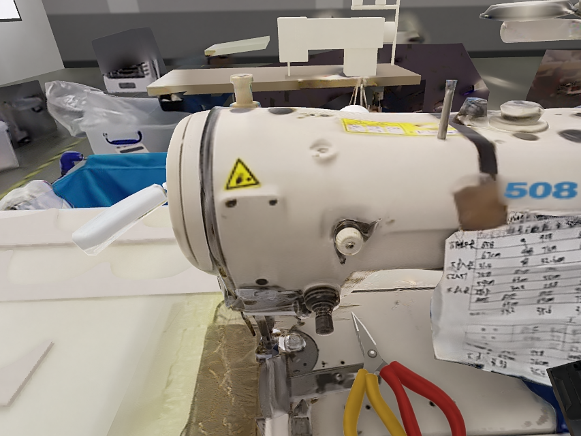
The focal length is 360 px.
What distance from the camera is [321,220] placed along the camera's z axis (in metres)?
0.219

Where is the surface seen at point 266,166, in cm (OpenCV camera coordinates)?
(-1.4, -3.1, 21.6)

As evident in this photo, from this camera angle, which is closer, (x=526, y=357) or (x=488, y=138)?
(x=488, y=138)

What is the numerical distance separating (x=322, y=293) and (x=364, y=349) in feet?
0.431

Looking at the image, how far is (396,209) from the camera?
0.707 feet

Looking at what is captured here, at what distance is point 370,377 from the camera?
0.324m

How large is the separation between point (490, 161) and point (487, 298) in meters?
0.097

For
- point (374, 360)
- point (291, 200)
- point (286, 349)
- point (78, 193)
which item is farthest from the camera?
point (78, 193)

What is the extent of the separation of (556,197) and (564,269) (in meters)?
0.050

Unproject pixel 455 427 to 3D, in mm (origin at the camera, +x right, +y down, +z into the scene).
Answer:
(135, 172, 285)

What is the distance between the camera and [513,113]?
23.5cm

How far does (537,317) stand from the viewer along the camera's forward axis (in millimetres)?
245

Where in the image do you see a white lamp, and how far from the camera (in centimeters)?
[112,226], 30.9 centimeters

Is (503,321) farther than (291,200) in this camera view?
Yes

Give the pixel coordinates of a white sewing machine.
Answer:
(400,187)

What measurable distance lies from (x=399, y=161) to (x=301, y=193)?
6.2 cm

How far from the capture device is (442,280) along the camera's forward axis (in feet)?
0.775

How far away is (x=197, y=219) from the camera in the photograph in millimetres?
222

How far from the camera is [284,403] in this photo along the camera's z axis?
31.9 centimetres
